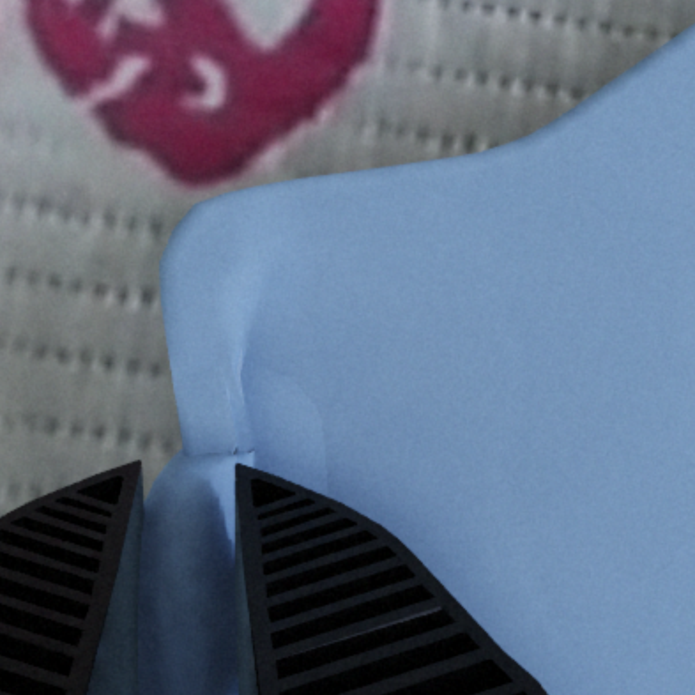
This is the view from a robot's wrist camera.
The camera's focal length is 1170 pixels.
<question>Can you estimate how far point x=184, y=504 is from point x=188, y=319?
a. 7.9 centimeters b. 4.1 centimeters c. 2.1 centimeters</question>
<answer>c</answer>
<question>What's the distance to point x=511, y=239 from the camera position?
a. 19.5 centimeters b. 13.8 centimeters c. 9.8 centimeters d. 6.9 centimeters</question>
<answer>b</answer>
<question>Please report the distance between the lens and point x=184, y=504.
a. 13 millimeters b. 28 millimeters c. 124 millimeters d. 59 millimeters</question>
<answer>c</answer>
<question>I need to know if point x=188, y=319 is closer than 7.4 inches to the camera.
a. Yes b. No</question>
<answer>a</answer>
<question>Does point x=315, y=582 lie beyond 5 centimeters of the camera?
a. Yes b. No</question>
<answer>a</answer>
